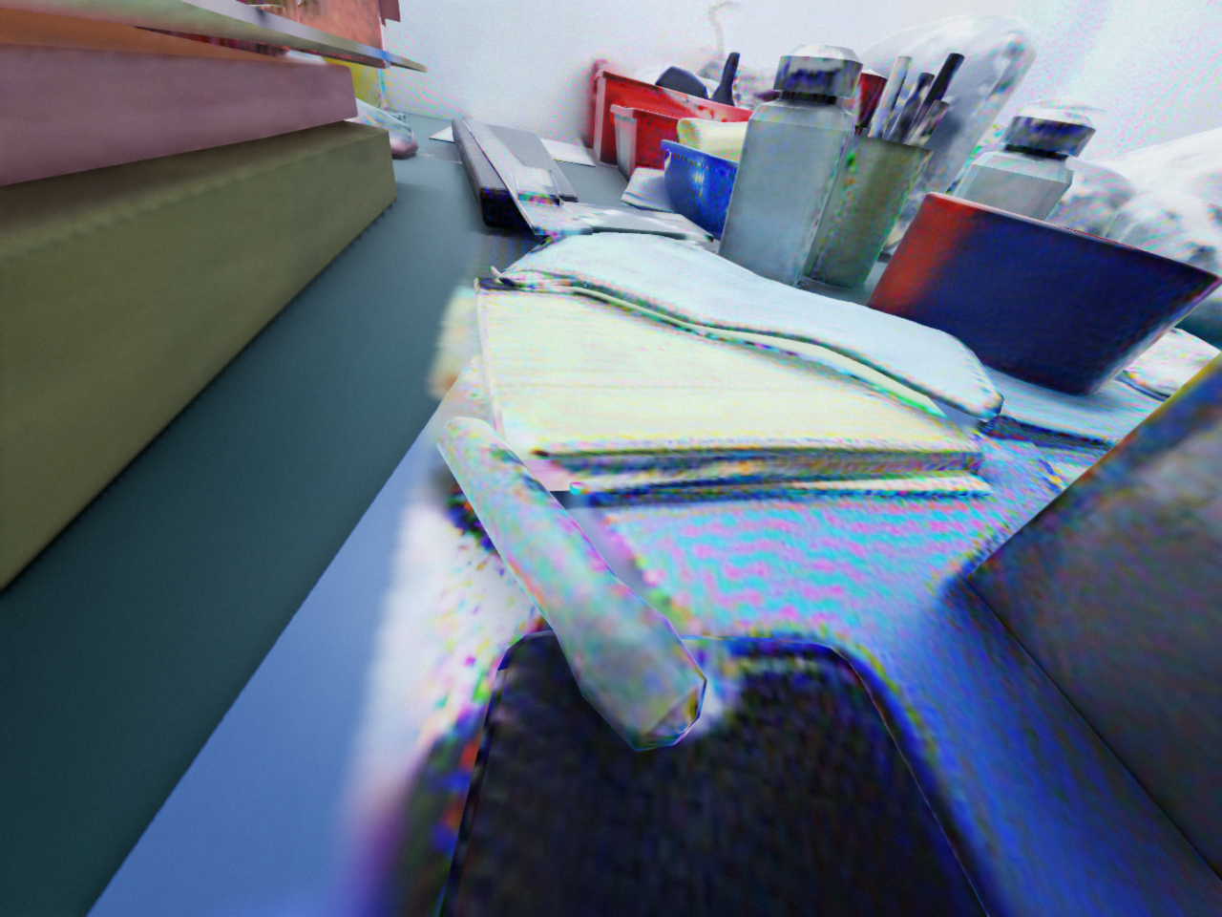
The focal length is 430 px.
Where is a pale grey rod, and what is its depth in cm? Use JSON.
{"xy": [608, 616], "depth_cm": 7.4}
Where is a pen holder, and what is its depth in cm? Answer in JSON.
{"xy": [893, 168], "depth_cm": 32.0}
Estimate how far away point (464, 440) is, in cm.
11.3
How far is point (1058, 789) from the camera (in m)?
0.087
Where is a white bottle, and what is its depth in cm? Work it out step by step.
Pixel: (798, 163)
Edge pixels: (742, 143), (838, 177)
Size in pixels = √((838 - 742)² + (177 - 143)²) = 102 px
Actual size ≈ 7.0 cm
Distance = focal length × actual size / size in pixels = 430 × 7.0 / 102 = 29.5 cm
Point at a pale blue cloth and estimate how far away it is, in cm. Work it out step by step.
Pixel: (797, 314)
Edge pixels: (536, 246), (992, 377)
Size in pixels = √((992 - 536)² + (377 - 246)²) = 474 px
Actual size ≈ 24.4 cm
Distance = focal length × actual size / size in pixels = 430 × 24.4 / 474 = 22.1 cm
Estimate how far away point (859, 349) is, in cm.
19.2
